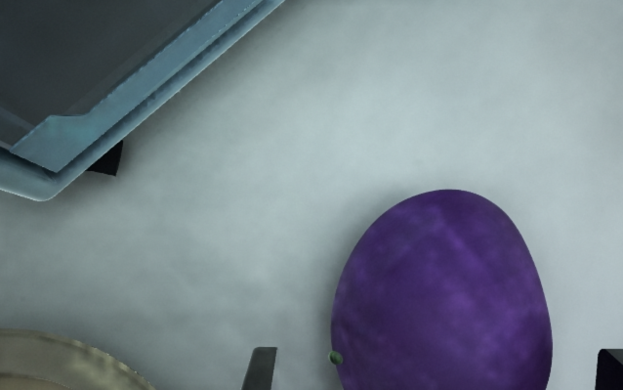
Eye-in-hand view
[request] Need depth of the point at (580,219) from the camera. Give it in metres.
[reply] approx. 0.221m
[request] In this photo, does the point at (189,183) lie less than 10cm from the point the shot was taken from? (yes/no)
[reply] no
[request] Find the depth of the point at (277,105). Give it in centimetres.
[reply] approx. 23.4cm
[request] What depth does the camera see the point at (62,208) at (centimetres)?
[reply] approx. 23.0cm
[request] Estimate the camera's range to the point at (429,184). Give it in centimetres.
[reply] approx. 22.6cm
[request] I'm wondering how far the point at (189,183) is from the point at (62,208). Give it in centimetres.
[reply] approx. 5.3cm
